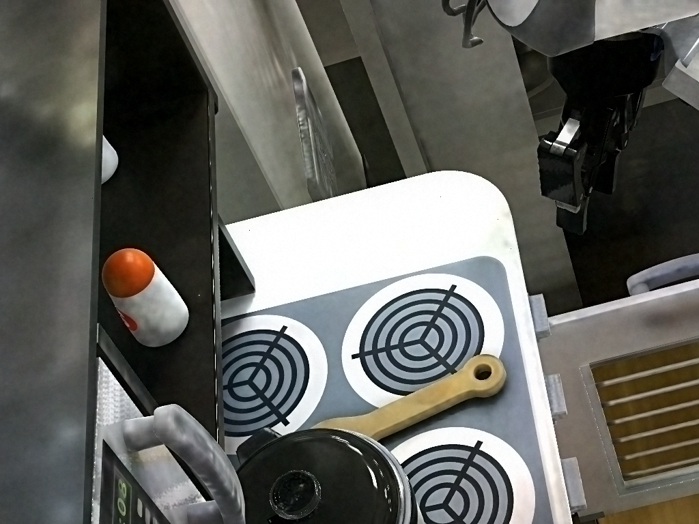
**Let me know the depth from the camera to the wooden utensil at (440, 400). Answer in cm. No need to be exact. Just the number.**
99

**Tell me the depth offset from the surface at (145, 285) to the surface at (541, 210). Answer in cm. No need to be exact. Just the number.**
83

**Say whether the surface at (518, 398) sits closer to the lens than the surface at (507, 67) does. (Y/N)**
Y

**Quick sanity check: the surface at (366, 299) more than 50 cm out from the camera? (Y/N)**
Y

